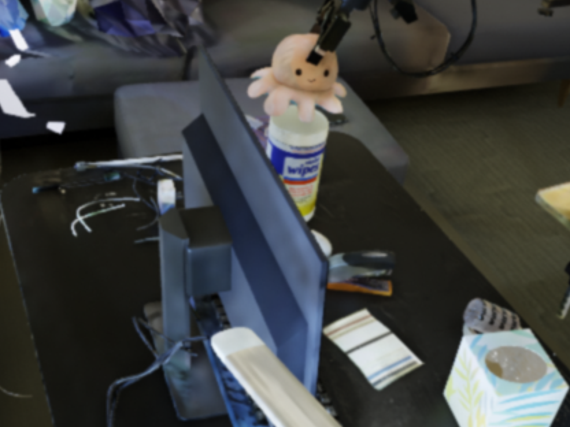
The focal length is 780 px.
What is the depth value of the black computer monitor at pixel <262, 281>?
0.97 meters
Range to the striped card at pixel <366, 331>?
1.30 meters
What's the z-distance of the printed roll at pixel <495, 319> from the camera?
1.28 meters
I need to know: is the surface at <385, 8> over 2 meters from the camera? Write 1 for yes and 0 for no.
1
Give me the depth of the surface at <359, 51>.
2.94 meters
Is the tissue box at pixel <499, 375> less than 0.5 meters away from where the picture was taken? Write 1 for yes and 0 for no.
0
